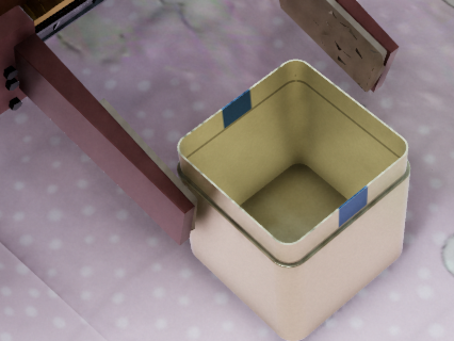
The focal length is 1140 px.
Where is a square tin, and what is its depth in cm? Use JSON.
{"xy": [302, 242], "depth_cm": 27.7}
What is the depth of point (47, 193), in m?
0.350
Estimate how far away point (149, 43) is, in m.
0.380
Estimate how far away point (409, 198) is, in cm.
34.1
